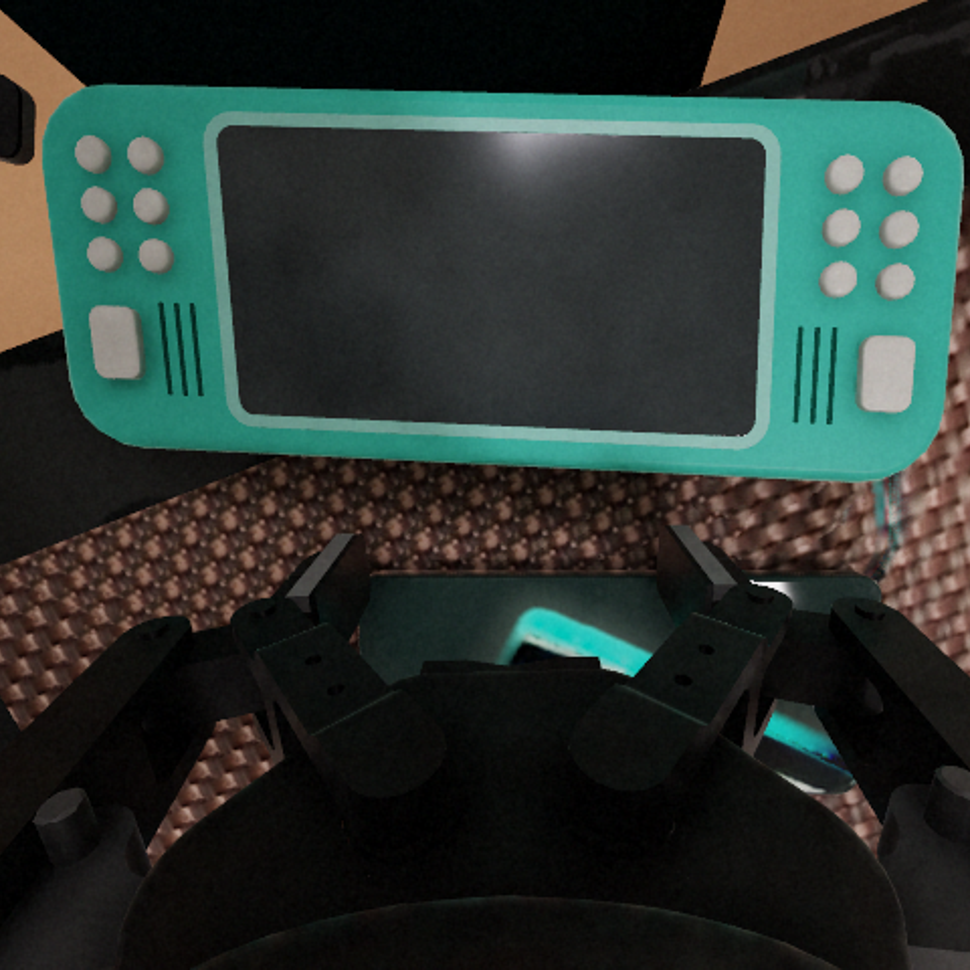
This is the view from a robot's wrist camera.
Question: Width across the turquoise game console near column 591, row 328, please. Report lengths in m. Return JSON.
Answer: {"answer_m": 0.086}

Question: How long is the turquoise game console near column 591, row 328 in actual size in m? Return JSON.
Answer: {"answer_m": 0.218}

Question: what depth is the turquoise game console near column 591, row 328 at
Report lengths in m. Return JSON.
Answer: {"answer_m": 0.123}

